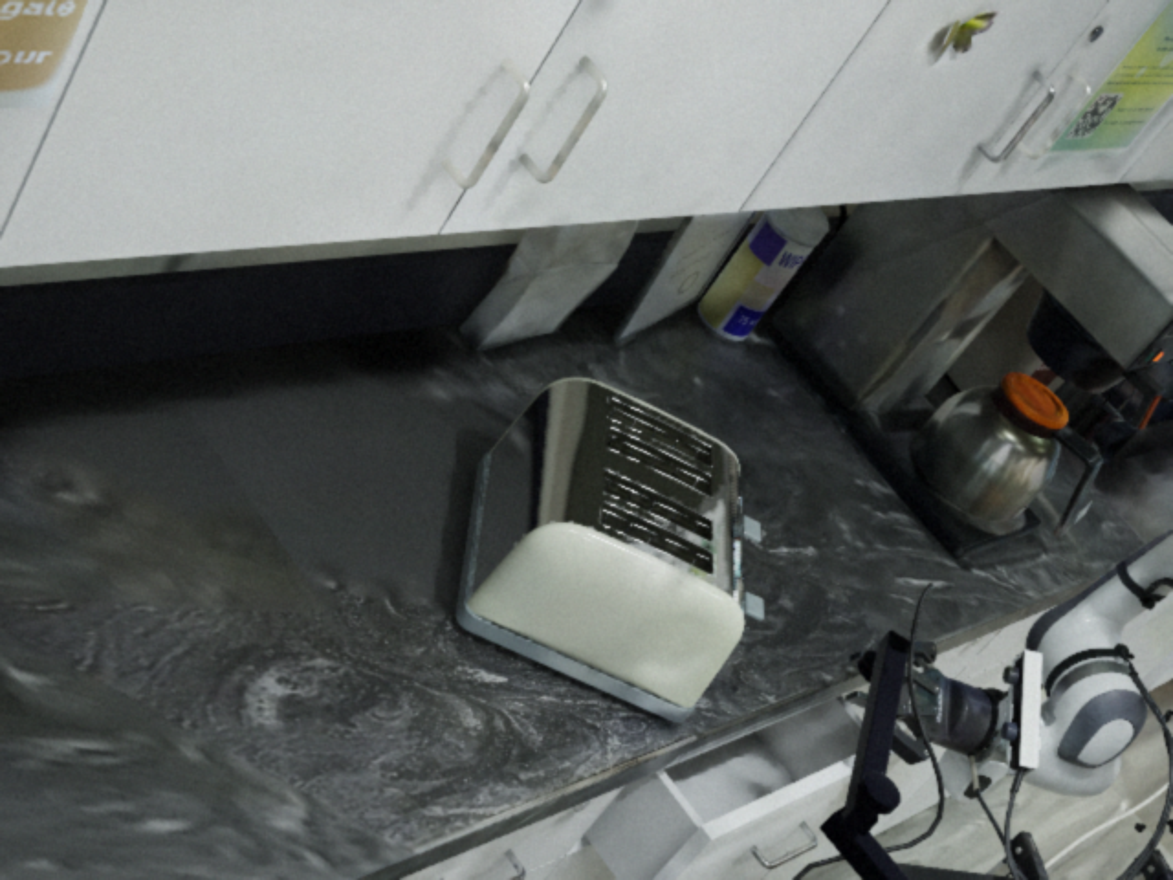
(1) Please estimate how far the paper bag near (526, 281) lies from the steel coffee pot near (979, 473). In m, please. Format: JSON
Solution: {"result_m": 0.68}
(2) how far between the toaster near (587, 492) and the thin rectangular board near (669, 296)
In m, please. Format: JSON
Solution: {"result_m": 0.68}
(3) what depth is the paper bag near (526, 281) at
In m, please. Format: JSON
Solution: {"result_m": 2.23}
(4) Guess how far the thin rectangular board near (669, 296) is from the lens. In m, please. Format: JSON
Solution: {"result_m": 2.53}
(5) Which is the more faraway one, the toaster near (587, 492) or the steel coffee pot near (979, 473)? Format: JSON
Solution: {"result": "steel coffee pot"}
